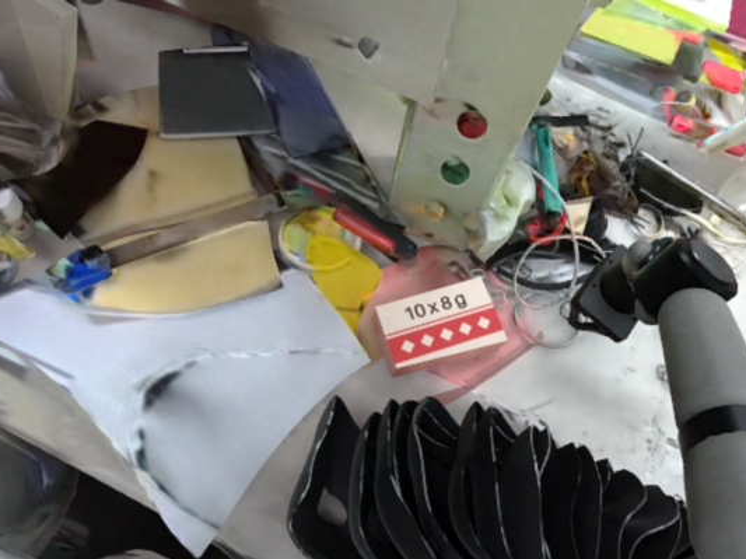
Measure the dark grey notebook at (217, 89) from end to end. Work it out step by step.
Physical size ~ 12.7 cm
Edge pixels: (158, 92), (261, 88)
Apparent size = sqrt((261 - 158)**2 + (92 - 88)**2) = 103 px
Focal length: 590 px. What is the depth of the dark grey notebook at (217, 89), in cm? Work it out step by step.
Depth = focal length * physical size / apparent size = 590 * 12.7 / 103 = 72.7 cm
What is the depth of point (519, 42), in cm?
50.5
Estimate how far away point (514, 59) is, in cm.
52.1
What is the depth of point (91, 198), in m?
0.71
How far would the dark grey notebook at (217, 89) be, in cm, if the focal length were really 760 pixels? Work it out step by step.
Depth = focal length * physical size / apparent size = 760 * 12.7 / 103 = 93.7 cm
